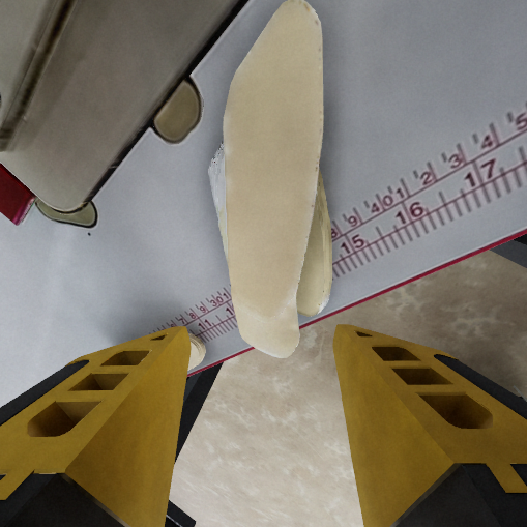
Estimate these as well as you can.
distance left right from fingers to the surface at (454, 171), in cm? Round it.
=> Compared with the fingertips, the surface at (454, 171) sits off to the side by 7cm right.
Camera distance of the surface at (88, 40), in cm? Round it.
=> The range from the camera to the surface at (88, 40) is 9cm.
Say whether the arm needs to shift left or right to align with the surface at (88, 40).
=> From the hand's current position, the surface at (88, 40) is to the left.
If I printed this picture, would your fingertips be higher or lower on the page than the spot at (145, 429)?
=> In the picture, the fingertips appear higher than the spot at (145, 429).
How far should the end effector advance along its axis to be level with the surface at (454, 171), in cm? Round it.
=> The approach depth from the fingertips to the surface at (454, 171) is about 3cm.
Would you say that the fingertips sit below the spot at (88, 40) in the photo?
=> Yes.
